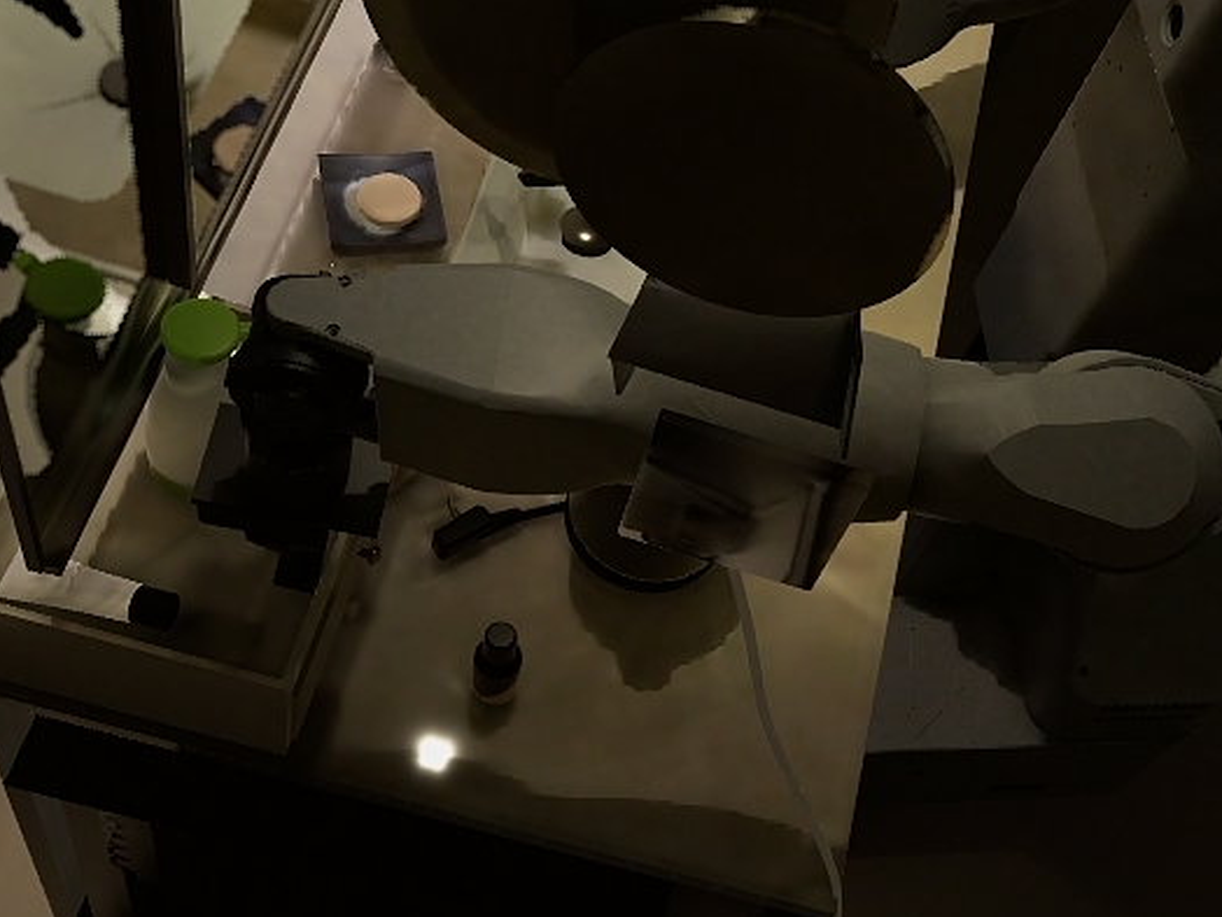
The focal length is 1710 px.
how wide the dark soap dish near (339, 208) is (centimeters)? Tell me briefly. Probably around 8.8 centimetres.
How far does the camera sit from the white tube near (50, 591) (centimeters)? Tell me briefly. It's 101.1 centimetres away.
